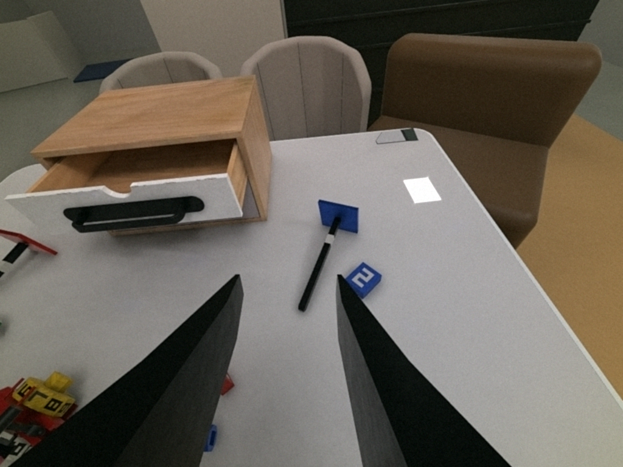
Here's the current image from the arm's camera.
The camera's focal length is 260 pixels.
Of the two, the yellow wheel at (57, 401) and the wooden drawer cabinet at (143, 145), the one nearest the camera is the yellow wheel.
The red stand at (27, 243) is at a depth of 0.518 m.
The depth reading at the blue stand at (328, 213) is 0.506 m.
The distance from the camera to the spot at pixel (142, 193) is 0.379 m.
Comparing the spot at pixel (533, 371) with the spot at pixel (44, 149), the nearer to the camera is the spot at pixel (533, 371).
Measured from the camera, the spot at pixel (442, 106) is 1.115 m away.
